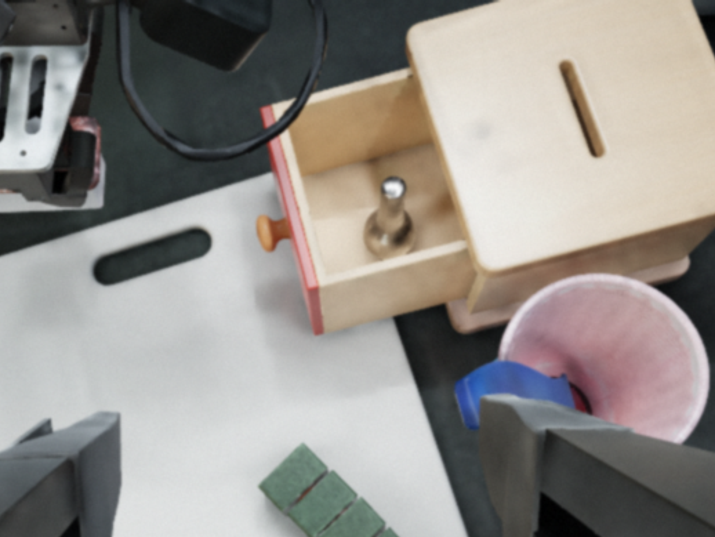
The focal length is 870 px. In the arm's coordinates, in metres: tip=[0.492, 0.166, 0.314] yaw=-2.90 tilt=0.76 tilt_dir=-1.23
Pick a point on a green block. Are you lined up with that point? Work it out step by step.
Green block: at (341, 533)
Where the gripper would land, going straight down: (333, 533)
Error right in the picture ≈ 0.004 m
Error up in the picture ≈ -0.001 m
Picture right, in the arm's axes = (cos(yaw), sin(yaw)) = (cos(-2.90), sin(-2.90)) = (-0.971, -0.239)
Picture up, in the arm's axes = (-sin(yaw), cos(yaw)) = (0.239, -0.971)
Move = error right × picture right + error up × picture up = 0.004 × (-0.971, -0.239) + (-0.001) × (0.239, -0.971) = (-0.004, 0.000) m
Target = tip + move = (0.492, 0.166) + (-0.004, 0.000) = (0.488, 0.166) m
Distance to move = √((-0.004)² + 0.000²) = 0.004 m
Lined up (within 0.02 m)? 0.004 < 0.02, so yes
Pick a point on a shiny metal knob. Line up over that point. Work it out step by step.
Shiny metal knob: at (388, 222)
Where the gripper would land, going straight down: (333, 533)
Error right in the picture ≈ 0.042 m
Error up in the picture ≈ 0.179 m
Picture right, in the arm's axes = (cos(yaw), sin(yaw)) = (cos(-2.90), sin(-2.90)) = (-0.971, -0.239)
Picture up, in the arm's axes = (-sin(yaw), cos(yaw)) = (0.239, -0.971)
Move = error right × picture right + error up × picture up = 0.042 × (-0.971, -0.239) + 0.179 × (0.239, -0.971) = (0.002, -0.184) m
Target = tip + move = (0.492, 0.166) + (0.002, -0.184) = (0.494, -0.018) m
Distance to move = √(0.002² + (-0.184)²) = 0.184 m
Lined up already (within 0.02 m)? 0.184 ≥ 0.02, so no
